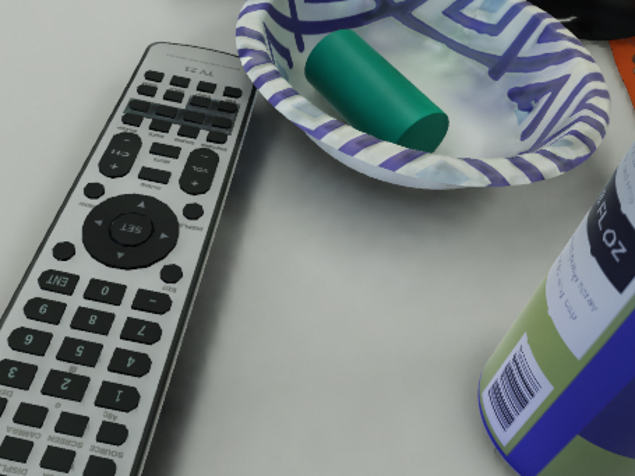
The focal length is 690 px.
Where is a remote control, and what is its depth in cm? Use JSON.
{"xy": [172, 131], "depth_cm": 24.7}
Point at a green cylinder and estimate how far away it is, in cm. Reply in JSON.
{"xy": [399, 102], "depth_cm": 26.1}
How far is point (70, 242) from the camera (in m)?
0.209
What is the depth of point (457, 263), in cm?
24.8
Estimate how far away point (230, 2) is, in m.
0.355
